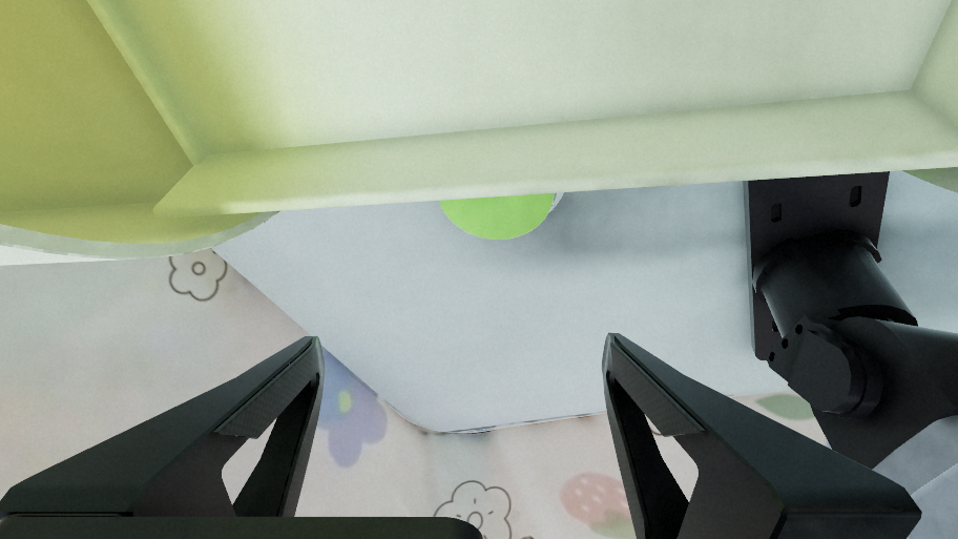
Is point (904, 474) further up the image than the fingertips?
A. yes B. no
B
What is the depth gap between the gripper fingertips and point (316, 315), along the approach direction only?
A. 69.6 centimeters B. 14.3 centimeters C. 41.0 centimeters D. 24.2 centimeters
D
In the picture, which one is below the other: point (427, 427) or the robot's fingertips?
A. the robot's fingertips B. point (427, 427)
B
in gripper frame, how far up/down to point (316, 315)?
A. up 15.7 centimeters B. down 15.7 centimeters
B
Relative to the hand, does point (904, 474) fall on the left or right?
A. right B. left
A
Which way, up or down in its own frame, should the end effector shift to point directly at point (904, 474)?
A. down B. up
A
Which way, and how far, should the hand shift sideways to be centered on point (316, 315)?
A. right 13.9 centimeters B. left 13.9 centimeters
B
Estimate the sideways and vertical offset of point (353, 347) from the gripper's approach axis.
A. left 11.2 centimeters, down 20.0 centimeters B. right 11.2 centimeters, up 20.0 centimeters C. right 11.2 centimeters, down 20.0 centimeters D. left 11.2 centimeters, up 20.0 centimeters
A
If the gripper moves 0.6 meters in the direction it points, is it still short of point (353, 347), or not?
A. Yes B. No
B
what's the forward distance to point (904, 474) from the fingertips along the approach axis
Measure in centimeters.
1.3 centimeters.
